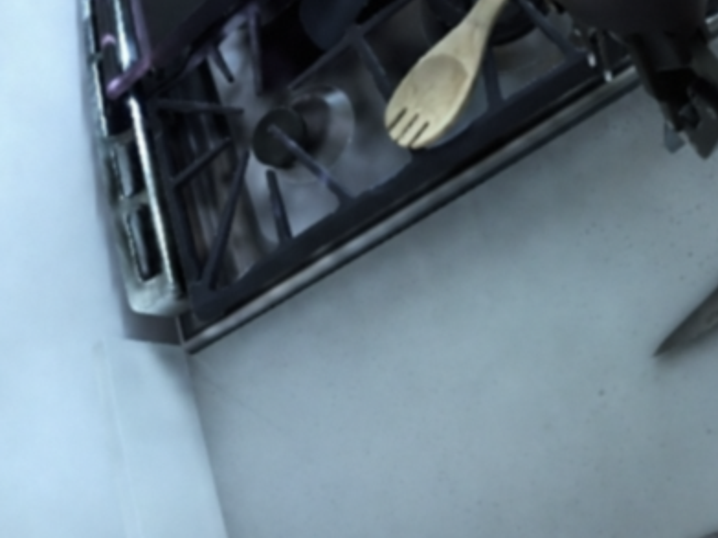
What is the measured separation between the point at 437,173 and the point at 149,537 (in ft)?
1.241

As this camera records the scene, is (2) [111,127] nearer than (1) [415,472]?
No

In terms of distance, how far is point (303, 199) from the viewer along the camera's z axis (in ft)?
1.868

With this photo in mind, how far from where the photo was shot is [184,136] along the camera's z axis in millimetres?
633

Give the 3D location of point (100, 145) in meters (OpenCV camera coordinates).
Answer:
(-0.289, -0.144, 0.609)

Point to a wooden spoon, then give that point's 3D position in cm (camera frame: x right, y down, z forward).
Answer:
(450, 68), at (7.2, -14.6, 41.5)

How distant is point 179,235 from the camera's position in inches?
21.55

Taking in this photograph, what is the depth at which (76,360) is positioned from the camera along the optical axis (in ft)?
1.603

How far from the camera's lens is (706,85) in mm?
205

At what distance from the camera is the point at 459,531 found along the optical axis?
39.8cm

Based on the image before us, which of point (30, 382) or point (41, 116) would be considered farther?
point (41, 116)

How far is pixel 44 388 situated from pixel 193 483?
166 millimetres

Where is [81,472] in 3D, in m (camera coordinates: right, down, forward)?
(-0.232, 0.176, 0.437)

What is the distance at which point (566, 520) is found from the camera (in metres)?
0.360

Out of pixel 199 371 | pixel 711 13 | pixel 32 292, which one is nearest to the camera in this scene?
pixel 711 13

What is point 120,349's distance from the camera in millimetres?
512

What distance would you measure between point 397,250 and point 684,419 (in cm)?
25.2

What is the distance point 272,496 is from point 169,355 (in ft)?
0.591
